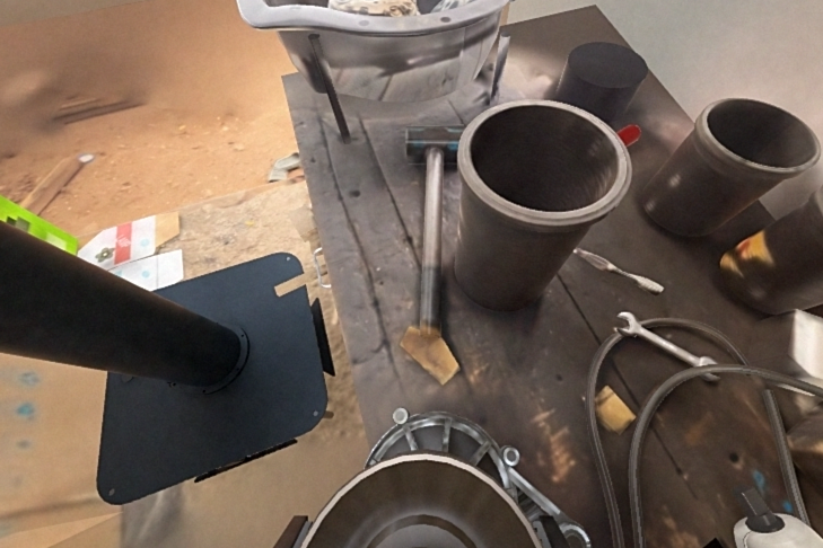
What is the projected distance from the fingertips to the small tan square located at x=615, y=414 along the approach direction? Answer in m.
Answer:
~0.194 m
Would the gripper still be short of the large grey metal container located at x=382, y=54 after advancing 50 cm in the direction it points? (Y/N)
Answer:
N
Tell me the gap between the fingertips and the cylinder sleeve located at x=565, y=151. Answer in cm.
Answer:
~27.8 cm
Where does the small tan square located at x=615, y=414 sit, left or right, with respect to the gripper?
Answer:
Right
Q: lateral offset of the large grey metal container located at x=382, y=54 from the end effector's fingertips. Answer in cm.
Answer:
Left by 5.5 cm
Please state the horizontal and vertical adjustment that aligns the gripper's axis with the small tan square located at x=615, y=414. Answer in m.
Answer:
Right by 0.180 m, then down by 0.049 m
